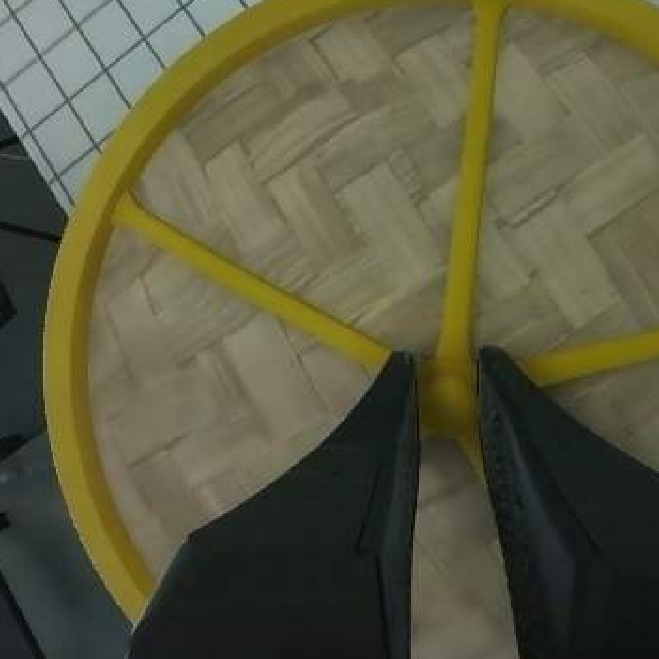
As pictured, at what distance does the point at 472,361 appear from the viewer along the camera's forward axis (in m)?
0.12

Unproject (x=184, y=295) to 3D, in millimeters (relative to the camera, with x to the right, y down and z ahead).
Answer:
(-40, -13, 147)

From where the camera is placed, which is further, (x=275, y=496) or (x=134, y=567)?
(x=134, y=567)

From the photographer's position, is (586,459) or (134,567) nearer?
(586,459)

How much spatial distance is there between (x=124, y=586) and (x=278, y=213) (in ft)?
0.42

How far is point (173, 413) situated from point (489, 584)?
0.10 metres

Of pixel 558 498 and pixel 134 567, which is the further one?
pixel 134 567

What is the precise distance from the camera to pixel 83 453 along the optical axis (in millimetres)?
174

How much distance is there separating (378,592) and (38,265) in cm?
152.8

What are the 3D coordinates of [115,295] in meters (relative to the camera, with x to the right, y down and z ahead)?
(-0.064, -0.015, 0.161)

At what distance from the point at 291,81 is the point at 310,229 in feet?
0.16

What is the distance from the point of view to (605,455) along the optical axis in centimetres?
6.3

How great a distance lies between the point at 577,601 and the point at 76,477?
165 millimetres

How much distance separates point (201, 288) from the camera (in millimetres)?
144

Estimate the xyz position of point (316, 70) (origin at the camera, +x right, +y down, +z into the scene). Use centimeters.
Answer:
(-0.4, -8.0, 12.7)

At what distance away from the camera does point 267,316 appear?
0.444ft

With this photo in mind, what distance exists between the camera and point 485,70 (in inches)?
4.37

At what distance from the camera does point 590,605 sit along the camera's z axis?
0.148 feet

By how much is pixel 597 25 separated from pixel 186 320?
15.2cm

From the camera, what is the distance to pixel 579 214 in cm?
11.0

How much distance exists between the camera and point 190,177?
143mm
